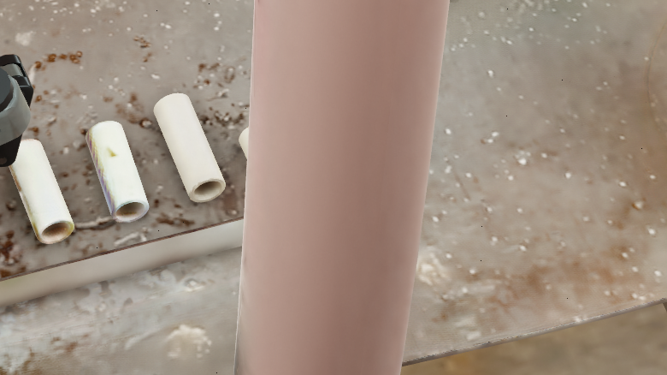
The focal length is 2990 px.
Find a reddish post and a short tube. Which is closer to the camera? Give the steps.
Reddish post: pixel (307, 374), depth: about 152.9 cm
Short tube: pixel (48, 200), depth: about 168.5 cm
Comparison: 152.9 < 168.5
Closer to the camera: reddish post
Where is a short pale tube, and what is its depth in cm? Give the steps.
Pixel: (177, 124)
Edge pixels: (167, 95), (211, 199)
Apparent span = sqrt((211 - 167)^2 + (199 - 95)^2) = 113 px
Physical span: about 6.7 cm
Distance from the camera = focal length * physical span / apparent span = 2990 * 6.7 / 113 = 177.3 cm
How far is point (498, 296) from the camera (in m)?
1.688
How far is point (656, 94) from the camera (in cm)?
177.3
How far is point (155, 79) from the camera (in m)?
1.765
